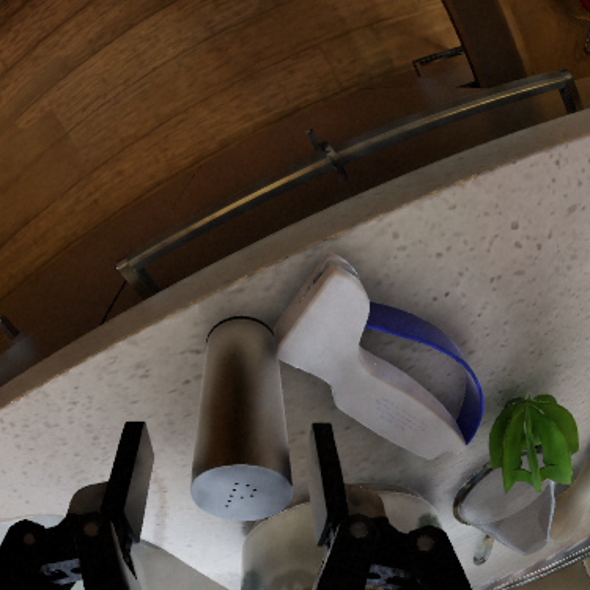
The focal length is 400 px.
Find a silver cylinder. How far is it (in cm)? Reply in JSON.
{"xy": [224, 486], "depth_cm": 11.4}
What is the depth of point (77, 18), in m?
0.697
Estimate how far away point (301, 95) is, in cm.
84.5
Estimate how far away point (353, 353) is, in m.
0.161
